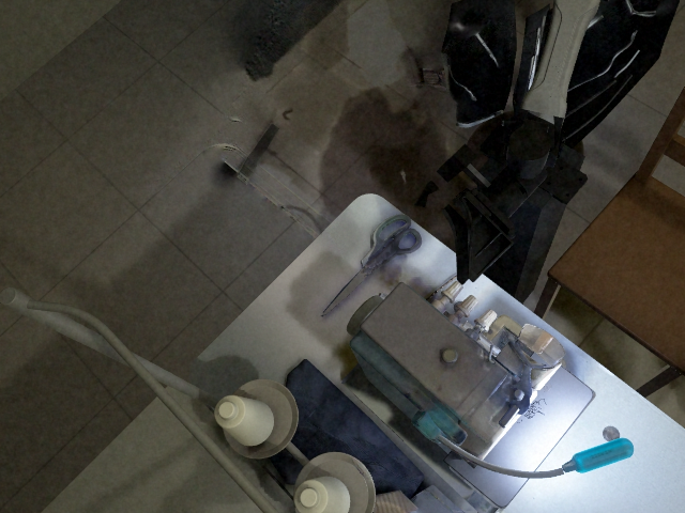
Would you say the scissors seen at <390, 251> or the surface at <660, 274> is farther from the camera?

the surface at <660, 274>

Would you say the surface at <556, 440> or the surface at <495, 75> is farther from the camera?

the surface at <495, 75>

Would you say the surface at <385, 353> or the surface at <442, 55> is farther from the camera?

the surface at <442, 55>

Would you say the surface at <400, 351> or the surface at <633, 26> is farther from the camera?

the surface at <633, 26>

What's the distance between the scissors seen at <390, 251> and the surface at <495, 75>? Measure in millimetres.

approximately 546 mm

